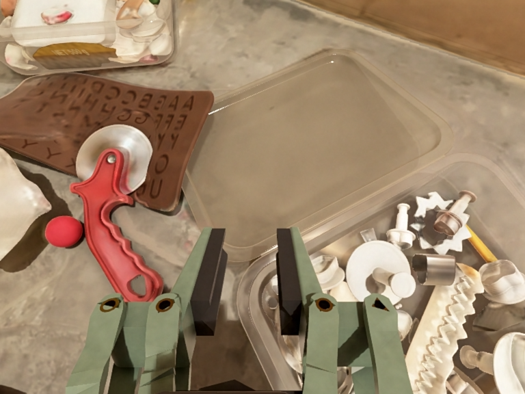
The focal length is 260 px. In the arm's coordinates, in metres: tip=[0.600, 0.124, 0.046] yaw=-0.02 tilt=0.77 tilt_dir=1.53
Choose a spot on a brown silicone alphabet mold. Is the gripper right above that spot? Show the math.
Brown silicone alphabet mold: pixel (46, 124)
Going straight down, the gripper lands at: (252, 250)
Gap right in the picture ~ -0.190 m
Gap up in the picture ~ 0.115 m
Picture right, in the arm's axes = (cos(yaw), sin(yaw)) = (cos(-0.02), sin(-0.02)) = (1.000, -0.020)
Picture up, in the arm's axes = (-sin(yaw), cos(yaw)) = (0.020, 1.000)
Move = gap right * picture right + gap up * picture up = -0.190 * (1.000, -0.020) + 0.115 * (0.020, 1.000) = (-0.188, 0.119) m
Goal = tip + move = (0.600, 0.124) + (-0.188, 0.119) = (0.412, 0.243) m
Distance to move = sqrt((-0.188)**2 + 0.119**2) = 0.222 m
Lined up (within 0.02 m)? 0.222 >= 0.02, so no
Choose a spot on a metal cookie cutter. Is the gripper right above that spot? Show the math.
Metal cookie cutter: pixel (441, 269)
Going straight down, the gripper lands at: (252, 250)
Gap right in the picture ~ 0.146 m
Gap up in the picture ~ -0.013 m
Picture right, in the arm's axes = (cos(yaw), sin(yaw)) = (cos(-0.02), sin(-0.02)) = (1.000, -0.020)
Picture up, in the arm's axes = (-sin(yaw), cos(yaw)) = (0.020, 1.000)
Move = gap right * picture right + gap up * picture up = 0.146 * (1.000, -0.020) + (-0.013) * (0.020, 1.000) = (0.146, -0.016) m
Goal = tip + move = (0.600, 0.124) + (0.146, -0.016) = (0.746, 0.108) m
Distance to move = sqrt(0.146**2 + (-0.016)**2) = 0.147 m
Lined up (within 0.02 m)? 0.147 >= 0.02, so no
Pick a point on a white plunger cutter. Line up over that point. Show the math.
White plunger cutter: pixel (376, 257)
Going straight down, the gripper lands at: (252, 250)
Gap right in the picture ~ 0.102 m
Gap up in the picture ~ -0.003 m
Picture right, in the arm's axes = (cos(yaw), sin(yaw)) = (cos(-0.02), sin(-0.02)) = (1.000, -0.020)
Picture up, in the arm's axes = (-sin(yaw), cos(yaw)) = (0.020, 1.000)
Move = gap right * picture right + gap up * picture up = 0.102 * (1.000, -0.020) + (-0.003) * (0.020, 1.000) = (0.102, -0.005) m
Goal = tip + move = (0.600, 0.124) + (0.102, -0.005) = (0.702, 0.119) m
Distance to move = sqrt(0.102**2 + (-0.005)**2) = 0.102 m
Already lined up (within 0.02 m)? 0.102 >= 0.02, so no
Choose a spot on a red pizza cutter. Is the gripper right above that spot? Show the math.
Red pizza cutter: pixel (124, 169)
Going straight down, the gripper lands at: (252, 250)
Gap right in the picture ~ -0.117 m
Gap up in the picture ~ 0.075 m
Picture right, in the arm's axes = (cos(yaw), sin(yaw)) = (cos(-0.02), sin(-0.02)) = (1.000, -0.020)
Picture up, in the arm's axes = (-sin(yaw), cos(yaw)) = (0.020, 1.000)
Move = gap right * picture right + gap up * picture up = -0.117 * (1.000, -0.020) + 0.075 * (0.020, 1.000) = (-0.116, 0.077) m
Goal = tip + move = (0.600, 0.124) + (-0.116, 0.077) = (0.484, 0.201) m
Distance to move = sqrt((-0.116)**2 + 0.077**2) = 0.139 m
Lined up (within 0.02 m)? 0.139 >= 0.02, so no
